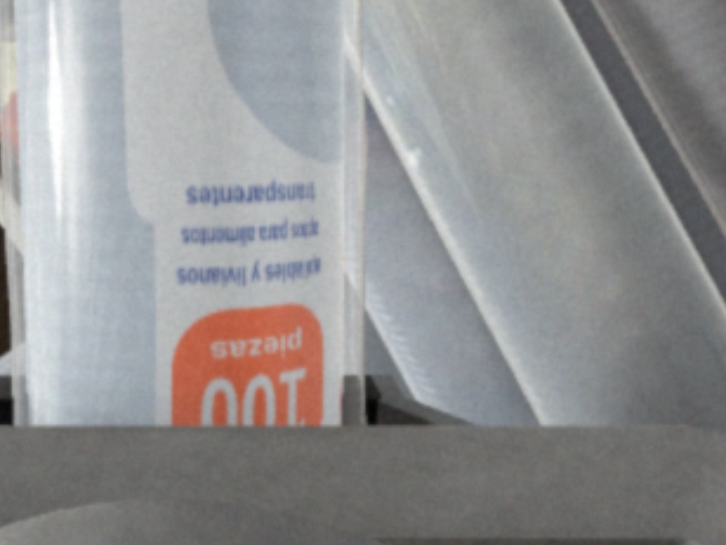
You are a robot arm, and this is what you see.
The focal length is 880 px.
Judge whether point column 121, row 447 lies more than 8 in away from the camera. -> no
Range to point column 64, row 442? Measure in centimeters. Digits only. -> 14.4
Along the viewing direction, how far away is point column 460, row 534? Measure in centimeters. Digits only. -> 13.0
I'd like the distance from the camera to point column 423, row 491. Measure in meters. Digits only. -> 0.140
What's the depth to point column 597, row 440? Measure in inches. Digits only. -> 6.3
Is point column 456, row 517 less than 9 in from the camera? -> yes
